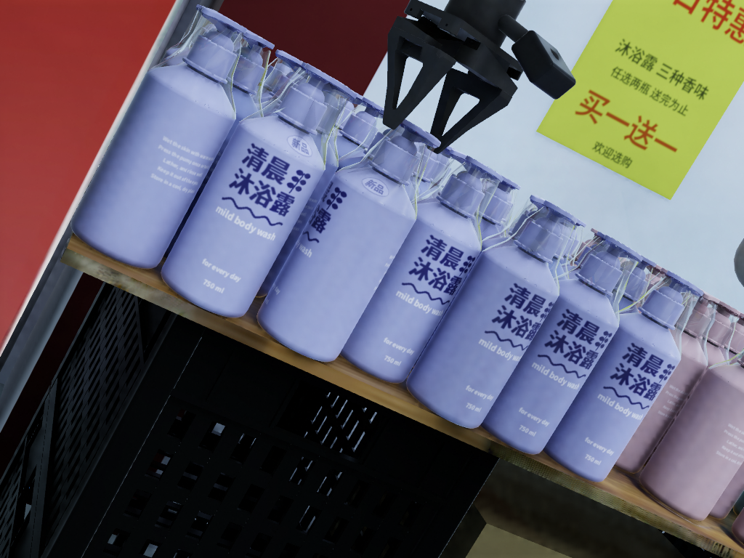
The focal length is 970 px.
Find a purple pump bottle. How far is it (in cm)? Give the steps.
Pixel: (364, 233)
Edge pixels: (288, 347), (416, 124)
Apparent span = sqrt((416 - 288)^2 + (347 - 124)^2) = 257 px
True span ≈ 21.7 cm
Distance from the camera = focal length * true span / apparent span = 970 * 21.7 / 257 = 81.9 cm
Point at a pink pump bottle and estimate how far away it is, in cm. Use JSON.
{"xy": [690, 463], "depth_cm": 102.4}
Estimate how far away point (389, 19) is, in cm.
148.9
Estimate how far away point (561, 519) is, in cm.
123.7
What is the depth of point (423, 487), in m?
0.94
